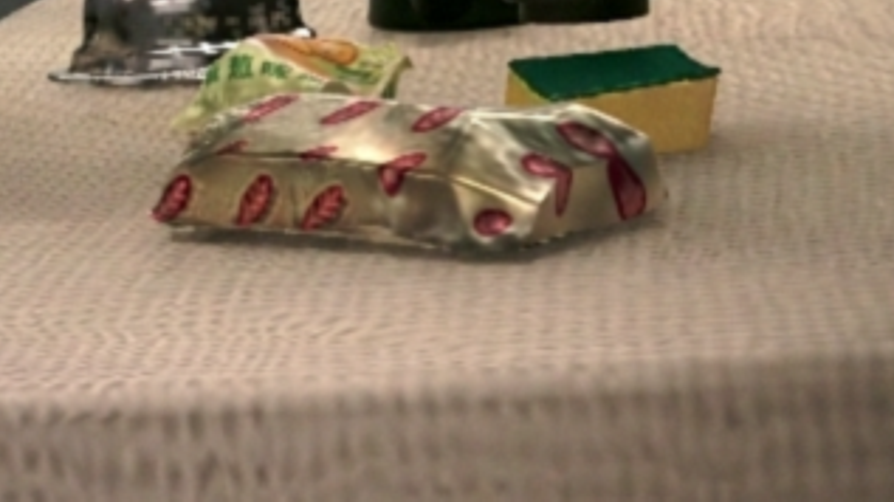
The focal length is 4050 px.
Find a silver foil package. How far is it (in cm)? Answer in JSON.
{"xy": [447, 156], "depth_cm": 126.7}
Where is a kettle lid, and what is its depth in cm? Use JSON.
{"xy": [633, 4], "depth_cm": 146.7}
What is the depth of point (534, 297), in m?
1.18
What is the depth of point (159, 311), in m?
1.20
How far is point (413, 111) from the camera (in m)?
1.30
